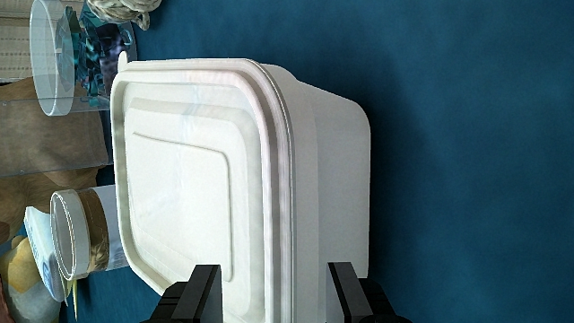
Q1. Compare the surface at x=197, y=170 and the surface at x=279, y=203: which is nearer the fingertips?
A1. The surface at x=279, y=203

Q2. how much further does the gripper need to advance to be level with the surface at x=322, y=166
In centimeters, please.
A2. Roughly 6.4 cm

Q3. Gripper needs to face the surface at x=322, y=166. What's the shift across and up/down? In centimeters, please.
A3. 1.9 cm to the right and 2.8 cm up

